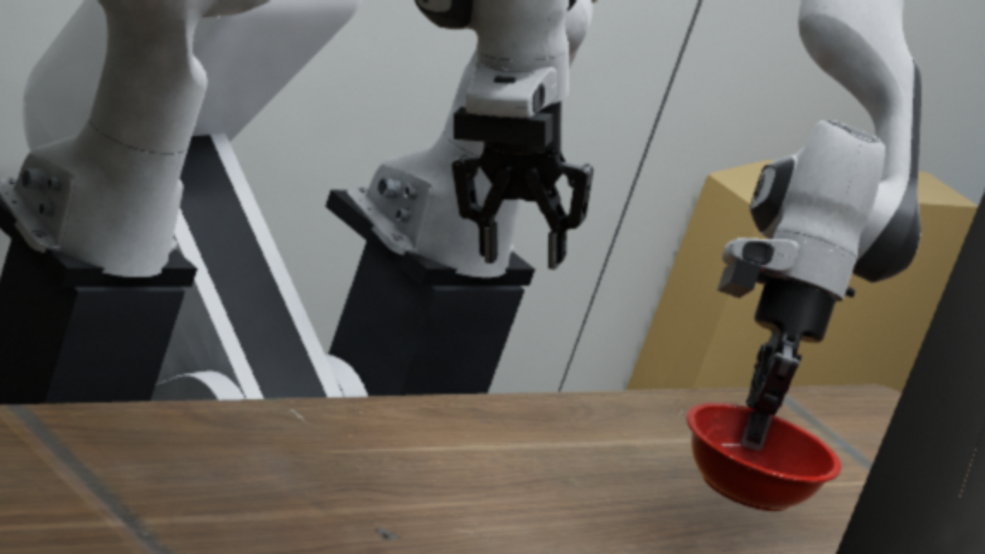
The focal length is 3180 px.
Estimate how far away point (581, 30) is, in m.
3.569
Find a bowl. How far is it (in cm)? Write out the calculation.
Pixel: (750, 475)
Edge pixels: (691, 433), (823, 486)
Size in pixels = √((823 − 691)² + (486 − 433)²) = 142 px
True size ≈ 14.2 cm
Distance = focal length × true size ÷ size in pixels = 3180 × 14.2 ÷ 142 = 318.0 cm
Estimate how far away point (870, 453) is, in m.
3.676
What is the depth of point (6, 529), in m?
2.845
